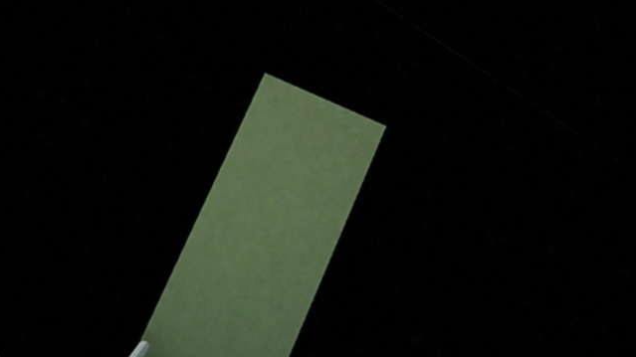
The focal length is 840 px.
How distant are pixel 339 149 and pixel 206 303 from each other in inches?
3.21

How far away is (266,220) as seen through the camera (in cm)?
32.6

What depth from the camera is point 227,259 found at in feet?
1.046

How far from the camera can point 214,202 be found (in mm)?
323

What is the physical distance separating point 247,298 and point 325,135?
0.240 feet

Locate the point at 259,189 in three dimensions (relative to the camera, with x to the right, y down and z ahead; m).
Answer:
(-0.023, 0.004, 0.328)

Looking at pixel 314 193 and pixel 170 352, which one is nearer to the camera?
pixel 170 352

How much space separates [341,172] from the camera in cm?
33.8

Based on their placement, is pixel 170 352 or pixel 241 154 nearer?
pixel 170 352

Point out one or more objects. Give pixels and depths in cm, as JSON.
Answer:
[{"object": "pale green slab", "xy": [315, 141], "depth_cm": 33.8}]

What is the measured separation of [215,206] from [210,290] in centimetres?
3.2

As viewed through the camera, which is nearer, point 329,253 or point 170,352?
point 170,352

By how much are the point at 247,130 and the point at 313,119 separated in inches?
1.08

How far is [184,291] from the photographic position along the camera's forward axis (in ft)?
1.025

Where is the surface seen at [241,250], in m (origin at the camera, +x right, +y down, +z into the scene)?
(-0.029, 0.027, 0.321)

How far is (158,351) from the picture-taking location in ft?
1.001

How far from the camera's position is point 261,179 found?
330 millimetres

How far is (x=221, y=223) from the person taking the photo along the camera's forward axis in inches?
12.67
